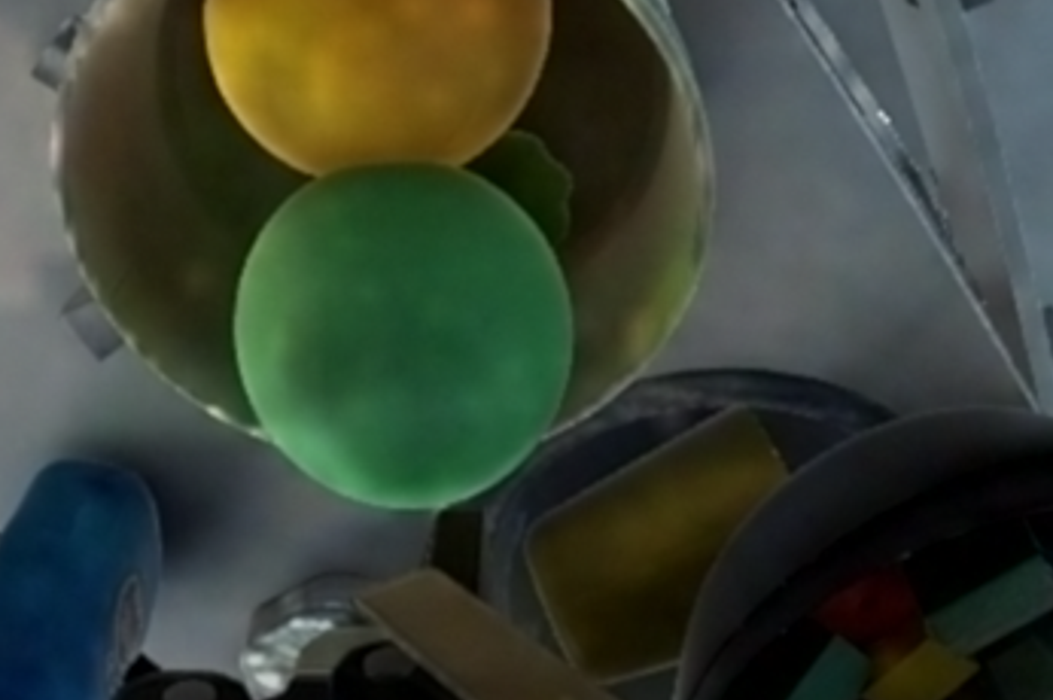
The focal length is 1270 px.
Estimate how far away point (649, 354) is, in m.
0.24
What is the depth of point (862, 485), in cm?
29.4
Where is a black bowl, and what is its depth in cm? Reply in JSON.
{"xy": [835, 488], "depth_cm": 30.2}
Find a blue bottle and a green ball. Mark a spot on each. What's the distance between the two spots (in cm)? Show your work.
Blue bottle: pixel (59, 613), depth ≈ 32.3 cm
Green ball: pixel (369, 281), depth ≈ 20.2 cm
Offset across the image ≈ 13.4 cm
Depth offset = 32.3 − 20.2 = 12.1 cm
Total distance = √(offset across the image² + depth offset²) = √(13.4² + 12.1²) = 18.1 cm
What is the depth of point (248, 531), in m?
0.39
